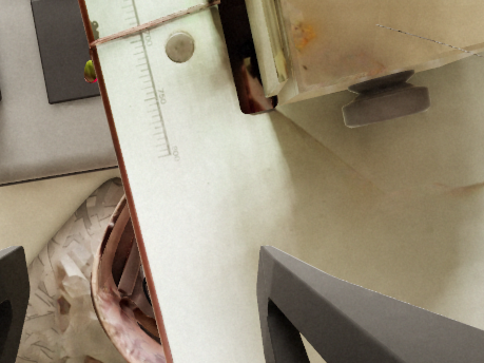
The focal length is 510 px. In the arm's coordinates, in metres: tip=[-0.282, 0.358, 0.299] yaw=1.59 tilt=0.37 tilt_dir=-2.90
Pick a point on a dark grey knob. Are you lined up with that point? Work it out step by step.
Dark grey knob: pixel (393, 89)
Where the gripper would land: (195, 181)
Gap right in the picture: about 0.143 m
Gap up in the picture: about 0.072 m
Picture right, in the arm's axes = (cos(yaw), sin(yaw)) = (cos(1.59), sin(1.59)) = (-0.019, 1.000)
Picture up, in the arm's axes = (-sin(yaw), cos(yaw)) = (-1.000, -0.019)
Move = gap right * picture right + gap up * picture up = 0.143 * (-0.019, 1.000) + 0.072 * (-1.000, -0.019) = (-0.075, 0.142) m
Target = tip + move = (-0.282, 0.358) + (-0.075, 0.142) = (-0.357, 0.500) m
Distance to move = sqrt((-0.075)^2 + 0.142^2) = 0.161 m
Lined up (within 0.02 m)? 0.161 >= 0.02, so no
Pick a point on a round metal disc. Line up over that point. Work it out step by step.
Round metal disc: pixel (185, 48)
Where the gripper would land: (195, 181)
Gap right in the picture: about -0.011 m
Gap up in the picture: about 0.114 m
Picture right, in the arm's axes = (cos(yaw), sin(yaw)) = (cos(1.59), sin(1.59)) = (-0.019, 1.000)
Picture up, in the arm's axes = (-sin(yaw), cos(yaw)) = (-1.000, -0.019)
Move = gap right * picture right + gap up * picture up = -0.011 * (-0.019, 1.000) + 0.114 * (-1.000, -0.019) = (-0.114, -0.013) m
Target = tip + move = (-0.282, 0.358) + (-0.114, -0.013) = (-0.396, 0.345) m
Distance to move = sqrt((-0.114)^2 + (-0.013)^2) = 0.115 m
Lined up before the move (within 0.02 m)? 0.115 >= 0.02, so no
